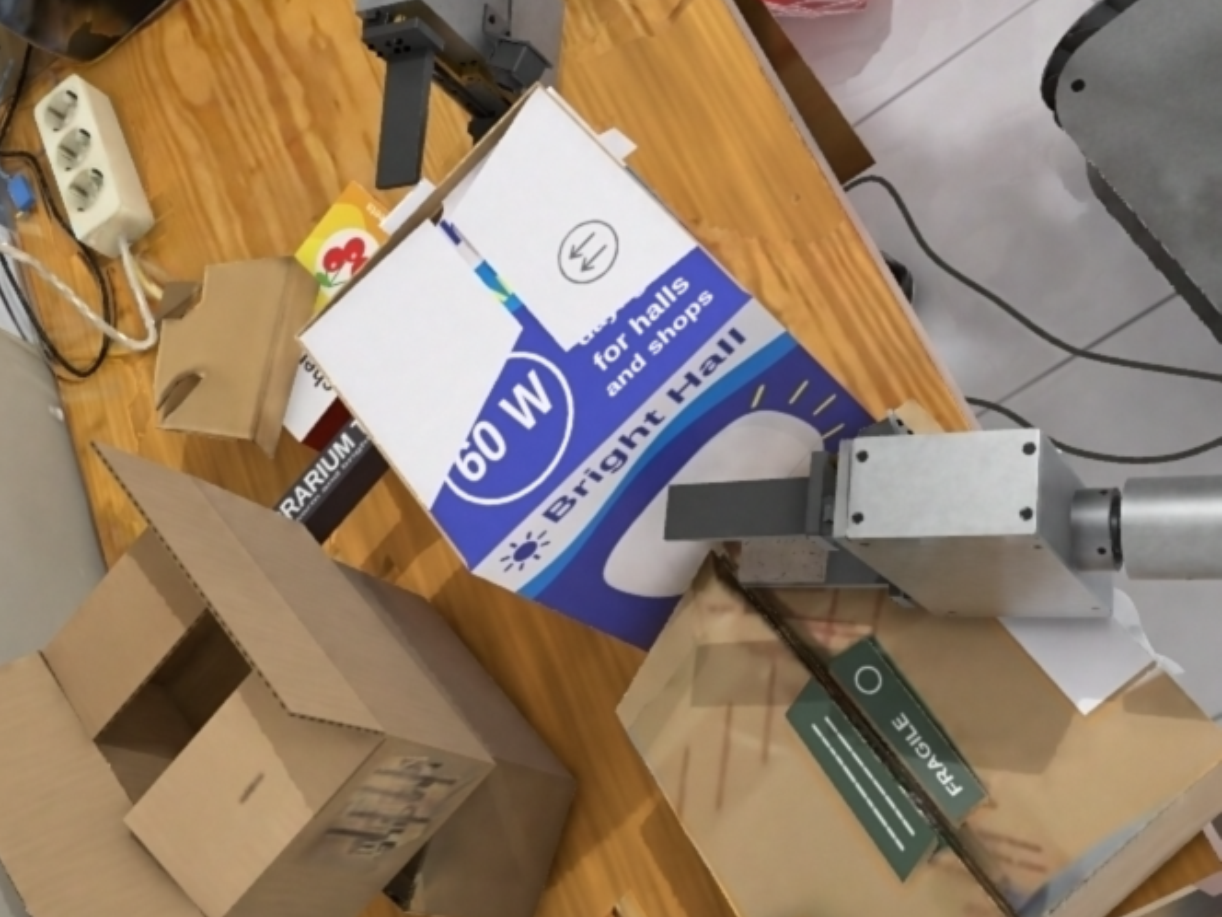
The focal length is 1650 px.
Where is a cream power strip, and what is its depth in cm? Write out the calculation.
Pixel: (78, 139)
Edge pixels: (57, 179), (128, 152)
Apparent span = √((128 - 57)² + (179 - 152)²) = 76 px
Actual span ≈ 6.2 cm
Distance from the camera = focal length · actual span / apparent span = 1650 · 6.2 / 76 = 134.6 cm
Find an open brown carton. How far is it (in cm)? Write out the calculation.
Pixel: (251, 755)
Edge pixels: (0, 863), (349, 580)
Apparent span = √((349 - 0)² + (863 - 580)²) = 449 px
Actual span ≈ 24.1 cm
Distance from the camera = focal length · actual span / apparent span = 1650 · 24.1 / 449 = 88.6 cm
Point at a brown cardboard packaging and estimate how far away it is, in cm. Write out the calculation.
Pixel: (201, 369)
Edge pixels: (201, 436), (249, 259)
Apparent span = √((249 - 201)² + (436 - 259)²) = 183 px
Actual span ≈ 12.6 cm
Distance from the camera = focal length · actual span / apparent span = 1650 · 12.6 / 183 = 113.6 cm
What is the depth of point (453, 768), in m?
0.858
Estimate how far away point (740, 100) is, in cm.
108.1
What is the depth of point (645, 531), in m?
0.831
